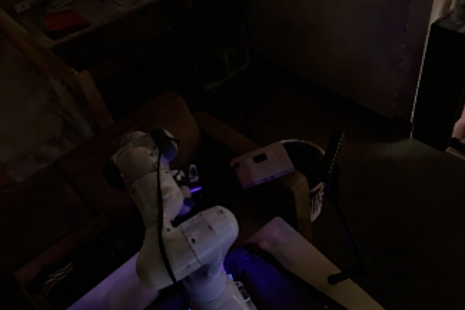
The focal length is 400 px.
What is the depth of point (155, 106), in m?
1.82
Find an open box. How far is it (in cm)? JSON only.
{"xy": [115, 290], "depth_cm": 140.9}
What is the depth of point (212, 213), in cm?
96.3
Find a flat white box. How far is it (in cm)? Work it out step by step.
Pixel: (271, 167)
Edge pixels: (236, 174), (288, 155)
Apparent size = √((288 − 236)² + (174 − 155)²) = 55 px
Physical size ≈ 22.9 cm
Distance from the camera = focal length × physical size / apparent size = 400 × 22.9 / 55 = 166.5 cm
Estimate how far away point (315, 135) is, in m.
2.81
